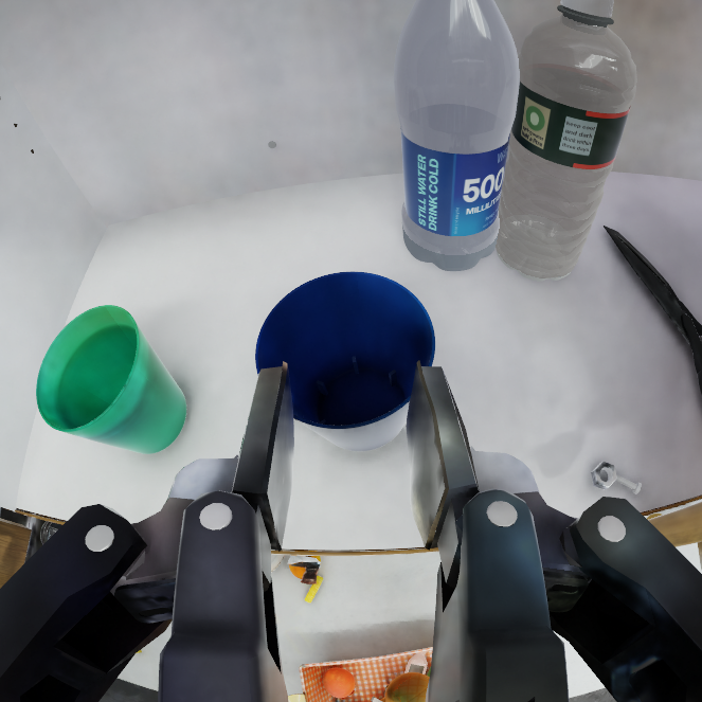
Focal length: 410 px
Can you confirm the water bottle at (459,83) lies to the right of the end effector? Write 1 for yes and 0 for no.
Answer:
1
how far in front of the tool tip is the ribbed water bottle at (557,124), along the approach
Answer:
0.124 meters
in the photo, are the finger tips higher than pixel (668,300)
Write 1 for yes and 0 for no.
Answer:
0
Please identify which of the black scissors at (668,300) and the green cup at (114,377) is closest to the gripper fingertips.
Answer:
the green cup
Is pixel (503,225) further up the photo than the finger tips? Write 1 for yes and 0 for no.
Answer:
1
